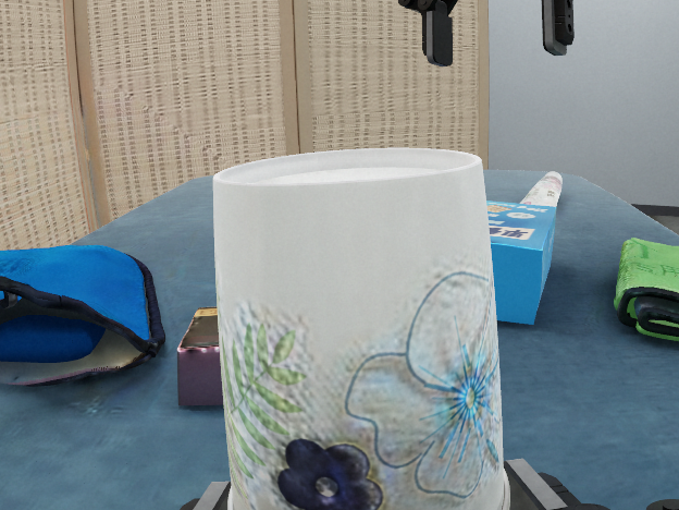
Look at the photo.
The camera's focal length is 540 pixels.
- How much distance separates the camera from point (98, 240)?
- ~23.1 inches.
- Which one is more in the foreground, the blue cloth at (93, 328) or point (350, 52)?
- The blue cloth at (93, 328).
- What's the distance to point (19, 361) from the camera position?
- ~11.5 inches.
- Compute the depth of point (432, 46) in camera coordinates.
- ~13.8 inches.
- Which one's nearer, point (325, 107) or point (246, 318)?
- Point (246, 318).
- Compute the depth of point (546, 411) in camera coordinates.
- ~9.2 inches.
